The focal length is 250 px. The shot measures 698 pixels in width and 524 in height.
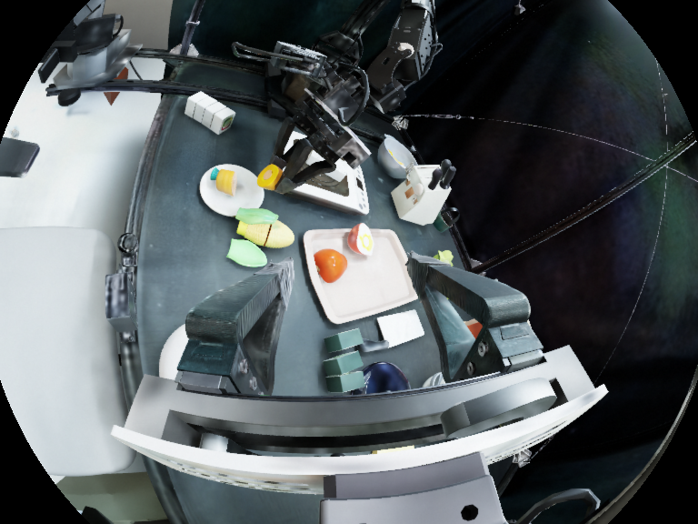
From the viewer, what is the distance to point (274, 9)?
0.366 m

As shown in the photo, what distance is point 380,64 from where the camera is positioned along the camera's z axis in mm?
219

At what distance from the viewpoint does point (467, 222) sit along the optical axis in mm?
672

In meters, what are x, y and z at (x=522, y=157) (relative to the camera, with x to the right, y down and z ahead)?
(0.456, -0.274, 0.521)

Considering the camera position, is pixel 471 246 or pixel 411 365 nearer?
pixel 411 365

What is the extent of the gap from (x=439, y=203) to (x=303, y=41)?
57.1 centimetres

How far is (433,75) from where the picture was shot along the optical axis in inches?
25.80

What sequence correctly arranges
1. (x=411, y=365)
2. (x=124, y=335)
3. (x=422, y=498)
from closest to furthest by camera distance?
(x=422, y=498) < (x=124, y=335) < (x=411, y=365)

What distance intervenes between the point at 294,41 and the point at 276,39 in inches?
2.14

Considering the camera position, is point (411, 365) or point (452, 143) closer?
point (411, 365)

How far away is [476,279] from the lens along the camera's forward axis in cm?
9.7

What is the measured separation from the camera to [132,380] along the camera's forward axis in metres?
0.177

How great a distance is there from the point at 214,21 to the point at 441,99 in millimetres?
719

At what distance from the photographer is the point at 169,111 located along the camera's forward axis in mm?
320

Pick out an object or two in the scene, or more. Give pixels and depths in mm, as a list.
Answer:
- halved toy apple (364, 238): 421 mm
- teal green block (335, 382): 290 mm
- red toy tomato (336, 263): 363 mm

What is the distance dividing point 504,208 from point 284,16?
2.472ft

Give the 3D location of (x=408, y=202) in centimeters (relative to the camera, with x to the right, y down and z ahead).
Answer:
(13.0, -13.0, 53.2)

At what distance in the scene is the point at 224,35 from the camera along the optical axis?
384mm
